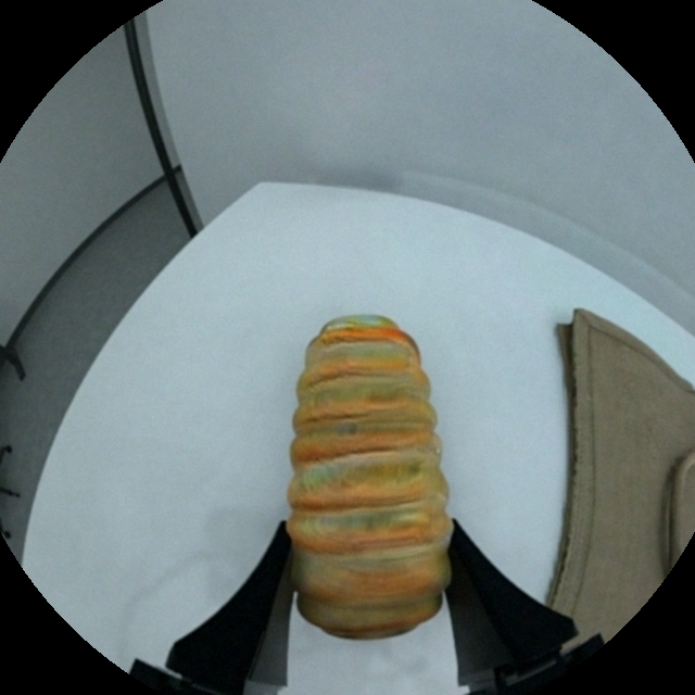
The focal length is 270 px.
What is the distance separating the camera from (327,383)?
0.107 meters

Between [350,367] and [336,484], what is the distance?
0.045m

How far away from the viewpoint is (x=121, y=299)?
4.175 feet

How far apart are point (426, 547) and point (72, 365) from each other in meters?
1.922

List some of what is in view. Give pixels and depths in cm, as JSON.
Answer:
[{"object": "long bread", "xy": [378, 466], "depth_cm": 8.9}]

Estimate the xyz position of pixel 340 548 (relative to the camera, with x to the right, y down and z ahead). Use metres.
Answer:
(-0.002, 0.067, 0.073)

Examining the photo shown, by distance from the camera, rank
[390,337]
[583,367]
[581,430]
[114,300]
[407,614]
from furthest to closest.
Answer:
[114,300], [583,367], [581,430], [390,337], [407,614]

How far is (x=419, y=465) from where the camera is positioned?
0.300ft

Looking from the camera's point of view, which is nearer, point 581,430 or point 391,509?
point 391,509

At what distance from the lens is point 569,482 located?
0.427 feet

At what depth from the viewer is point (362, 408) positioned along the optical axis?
0.320ft

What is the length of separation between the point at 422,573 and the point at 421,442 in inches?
1.97

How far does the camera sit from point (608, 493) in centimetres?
11.3

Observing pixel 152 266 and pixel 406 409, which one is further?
pixel 152 266

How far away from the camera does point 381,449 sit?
90mm

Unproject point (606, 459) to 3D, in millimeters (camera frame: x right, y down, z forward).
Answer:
(199, 86, 127)

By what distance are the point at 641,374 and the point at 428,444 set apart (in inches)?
10.42

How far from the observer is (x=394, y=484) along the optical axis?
83mm
